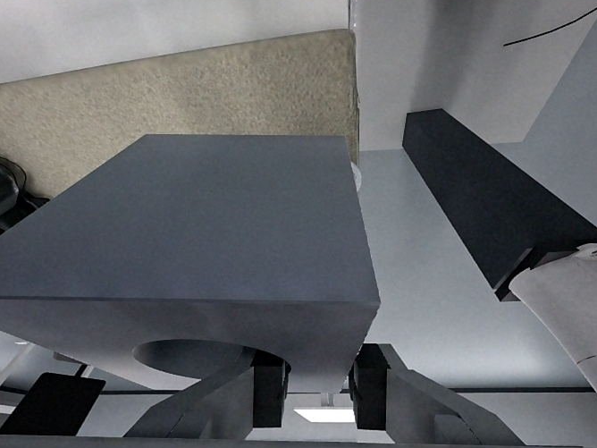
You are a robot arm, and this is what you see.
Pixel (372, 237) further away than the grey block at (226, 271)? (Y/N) Y.
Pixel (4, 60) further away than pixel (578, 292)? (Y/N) N.
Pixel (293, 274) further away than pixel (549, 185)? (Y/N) N.
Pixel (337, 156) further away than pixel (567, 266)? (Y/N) N.
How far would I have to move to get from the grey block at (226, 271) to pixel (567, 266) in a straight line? Around 0.542 m.
